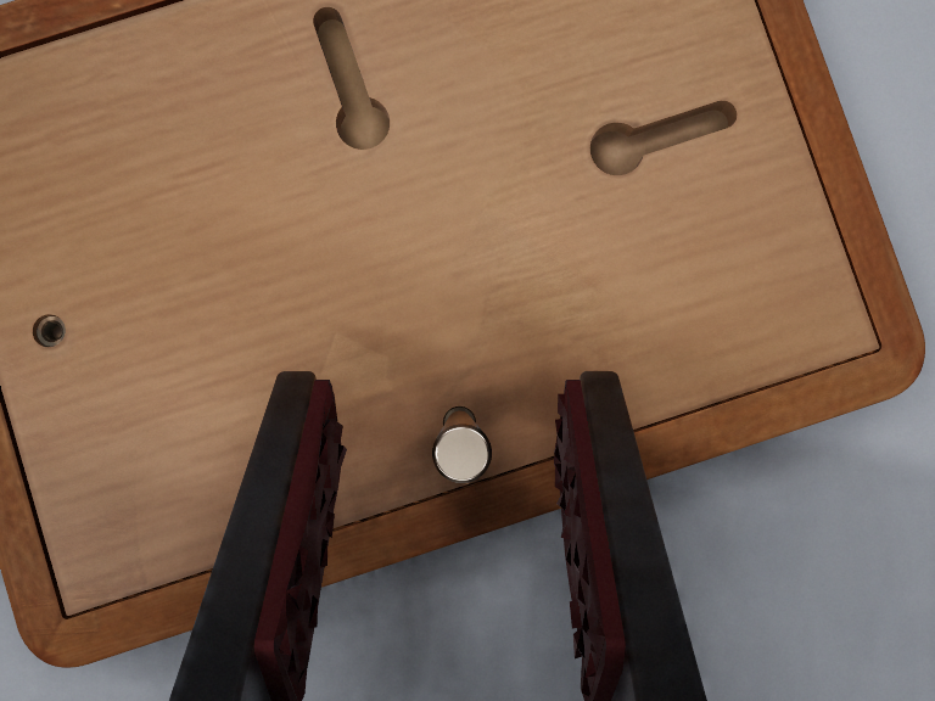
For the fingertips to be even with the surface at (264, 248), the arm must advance 3.8 cm.
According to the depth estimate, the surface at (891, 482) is 15.1 cm from the camera.
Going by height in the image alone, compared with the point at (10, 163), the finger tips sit lower.
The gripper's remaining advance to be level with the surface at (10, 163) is 4.9 cm.
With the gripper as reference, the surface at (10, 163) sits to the left.
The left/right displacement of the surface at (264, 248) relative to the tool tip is 3.5 cm left.
